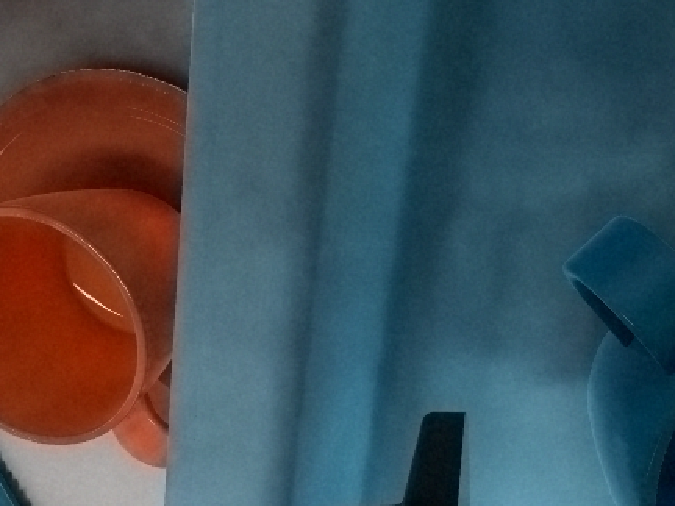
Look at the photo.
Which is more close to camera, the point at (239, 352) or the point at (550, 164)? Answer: point at (239, 352)
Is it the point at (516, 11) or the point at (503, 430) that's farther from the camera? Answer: point at (503, 430)
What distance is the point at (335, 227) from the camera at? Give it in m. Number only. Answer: 0.146
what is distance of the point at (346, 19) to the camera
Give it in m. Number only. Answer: 0.128
